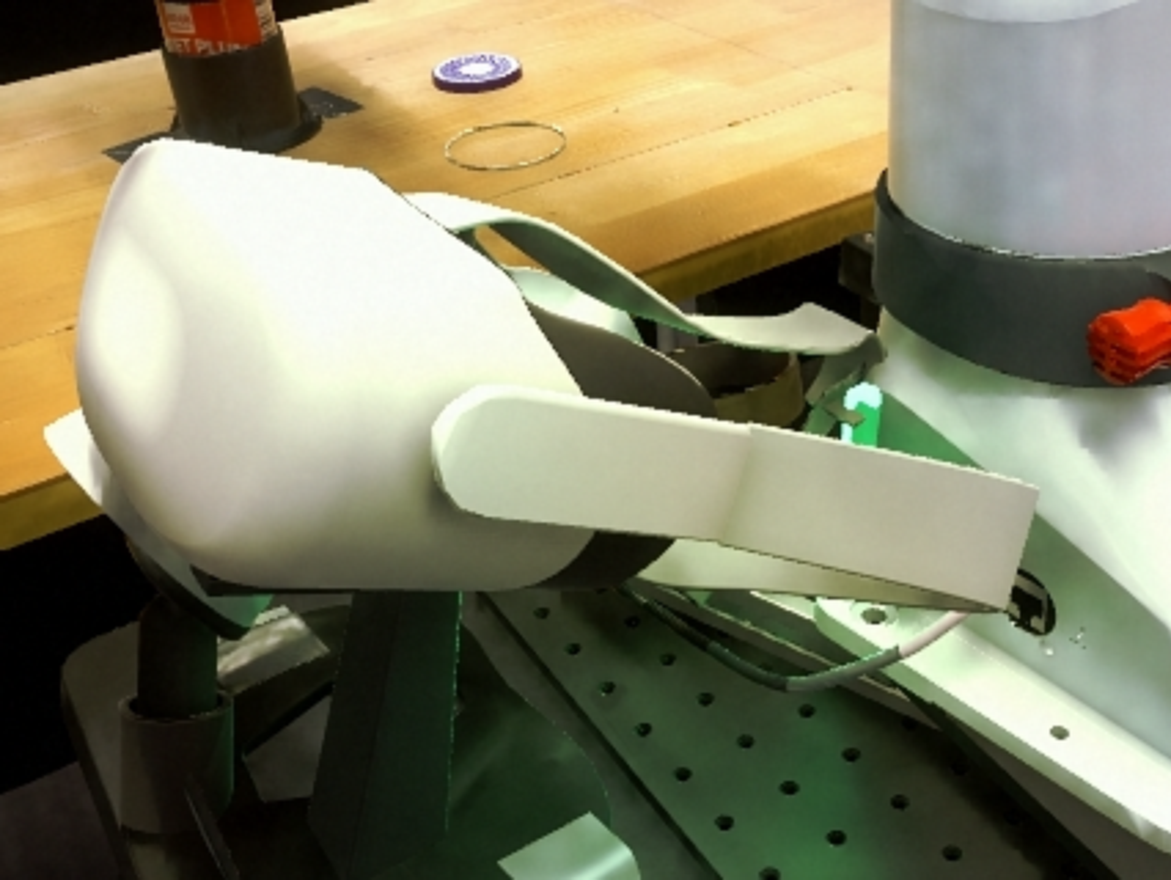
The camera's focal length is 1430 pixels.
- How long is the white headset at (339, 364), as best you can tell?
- Around 23.8 centimeters, longest side.
